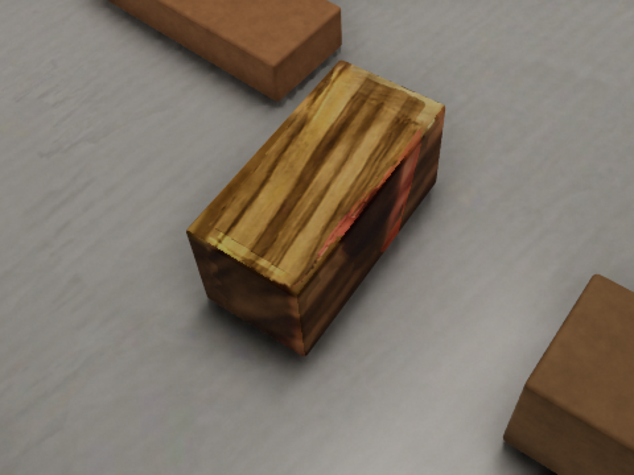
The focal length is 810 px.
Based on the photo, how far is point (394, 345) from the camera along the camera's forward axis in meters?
0.183

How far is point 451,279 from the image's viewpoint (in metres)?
0.192

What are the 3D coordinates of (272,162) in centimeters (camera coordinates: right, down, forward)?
(-1.0, -1.6, 17.6)

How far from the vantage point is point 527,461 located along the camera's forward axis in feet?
0.548

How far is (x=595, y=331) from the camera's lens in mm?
150

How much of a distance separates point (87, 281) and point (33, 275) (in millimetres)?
14

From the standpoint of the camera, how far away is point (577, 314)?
0.499 feet

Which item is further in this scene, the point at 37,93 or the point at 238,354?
the point at 37,93

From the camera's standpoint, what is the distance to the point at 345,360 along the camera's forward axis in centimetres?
18.1

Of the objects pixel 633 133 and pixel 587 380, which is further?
pixel 633 133

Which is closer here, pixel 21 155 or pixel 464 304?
pixel 464 304

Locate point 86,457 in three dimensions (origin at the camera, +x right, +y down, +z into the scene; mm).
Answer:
(-49, 47, 172)

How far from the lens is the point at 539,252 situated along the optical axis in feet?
0.639

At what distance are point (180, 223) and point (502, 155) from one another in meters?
0.085

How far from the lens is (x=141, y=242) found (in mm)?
202

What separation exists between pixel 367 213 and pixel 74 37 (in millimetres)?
126

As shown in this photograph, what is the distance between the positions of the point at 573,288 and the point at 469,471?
0.168 feet
